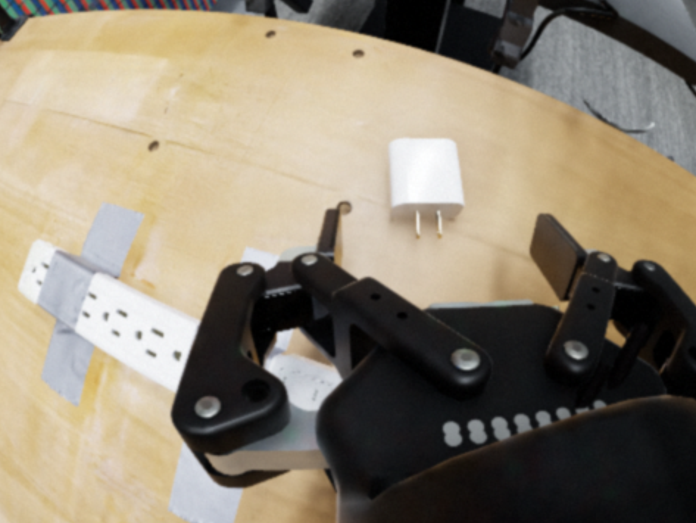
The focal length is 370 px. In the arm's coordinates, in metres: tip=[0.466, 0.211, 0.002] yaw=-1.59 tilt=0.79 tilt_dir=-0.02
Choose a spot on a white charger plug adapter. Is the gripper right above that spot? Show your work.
White charger plug adapter: pixel (412, 180)
Going straight down, the gripper lands at: (419, 251)
Error right in the picture ≈ -0.006 m
Error up in the picture ≈ 0.033 m
Picture right, in the arm's axes = (cos(yaw), sin(yaw)) = (cos(-1.59), sin(-1.59)) = (-0.019, -1.000)
Picture up, in the arm's axes = (-sin(yaw), cos(yaw)) = (1.000, -0.019)
Move = error right × picture right + error up × picture up = -0.006 × (-0.019, -1.000) + 0.033 × (1.000, -0.019) = (0.033, 0.005) m
New position = tip + move = (0.466, 0.211) + (0.033, 0.005) = (0.499, 0.216) m
Length of the move = √(0.033² + 0.005²) = 0.033 m
Lined up (within 0.02 m)? 0.033 ≥ 0.02, so no
